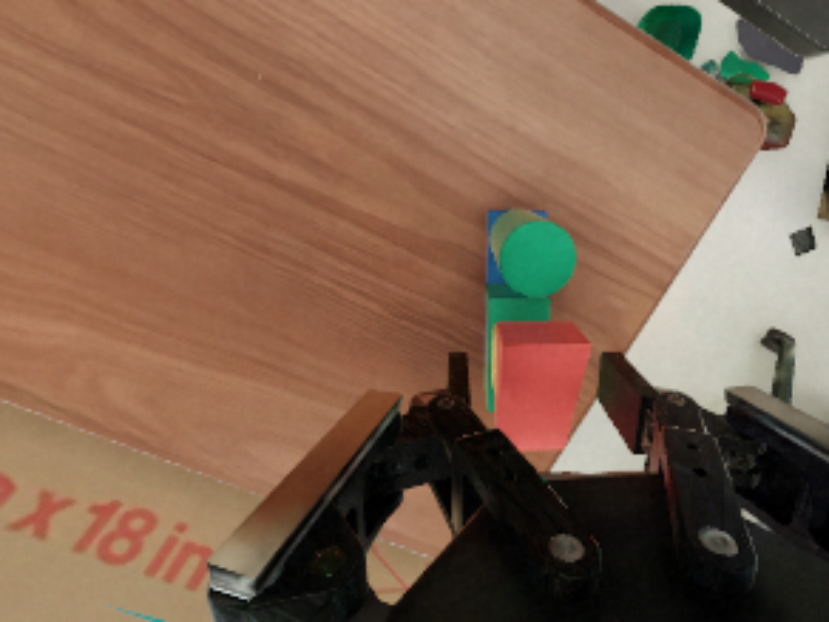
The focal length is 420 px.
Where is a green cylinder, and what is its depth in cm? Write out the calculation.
Position in the image: (540, 248)
Edge pixels: (505, 278), (559, 224)
Apparent size = √((559 − 505)² + (278 − 224)²) = 76 px
True size ≈ 2.8 cm
Depth = focal length × true size / apparent size = 420 × 2.8 / 76 = 15.5 cm
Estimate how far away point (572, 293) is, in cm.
24.3
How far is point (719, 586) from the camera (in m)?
0.066
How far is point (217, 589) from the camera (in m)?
0.065
